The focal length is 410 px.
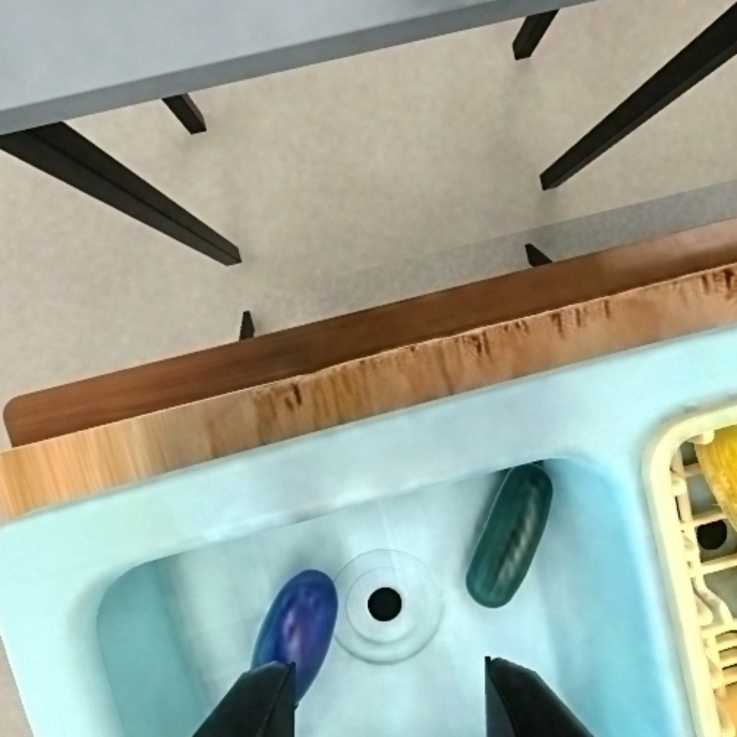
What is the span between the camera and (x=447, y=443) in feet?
0.493

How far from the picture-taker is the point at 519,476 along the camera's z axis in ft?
0.629

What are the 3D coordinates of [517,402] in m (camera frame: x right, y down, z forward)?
(0.055, 0.012, 0.150)

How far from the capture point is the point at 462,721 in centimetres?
21.8

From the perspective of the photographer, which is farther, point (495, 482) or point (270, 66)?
point (270, 66)

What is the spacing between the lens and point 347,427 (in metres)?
0.153

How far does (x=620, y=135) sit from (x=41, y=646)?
2.866 feet

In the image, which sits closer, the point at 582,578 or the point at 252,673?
the point at 252,673

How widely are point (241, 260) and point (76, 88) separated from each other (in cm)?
68.0

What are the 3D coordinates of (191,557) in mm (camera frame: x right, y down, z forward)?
(-86, 93, 208)

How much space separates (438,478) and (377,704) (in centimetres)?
14.9

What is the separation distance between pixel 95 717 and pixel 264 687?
0.103 meters

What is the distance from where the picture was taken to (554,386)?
149mm

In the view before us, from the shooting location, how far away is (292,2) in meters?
0.233

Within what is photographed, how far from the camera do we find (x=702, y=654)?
15.2 centimetres

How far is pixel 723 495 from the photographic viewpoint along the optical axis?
0.184m

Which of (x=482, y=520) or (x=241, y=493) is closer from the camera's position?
(x=241, y=493)
